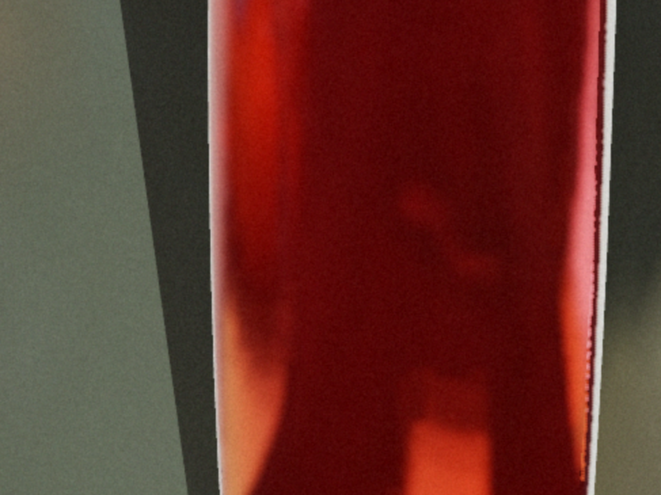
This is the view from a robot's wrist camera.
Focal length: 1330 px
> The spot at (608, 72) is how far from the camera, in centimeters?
The depth is 7.2 cm.
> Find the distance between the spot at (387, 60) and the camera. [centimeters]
6.8 cm, roughly.
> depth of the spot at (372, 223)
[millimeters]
I'd estimate 73 mm.
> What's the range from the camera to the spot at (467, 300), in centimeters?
Looks like 7.5 cm.
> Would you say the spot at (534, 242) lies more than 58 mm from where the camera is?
yep
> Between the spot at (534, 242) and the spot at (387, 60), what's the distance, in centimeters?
Roughly 1.3 cm in a straight line.
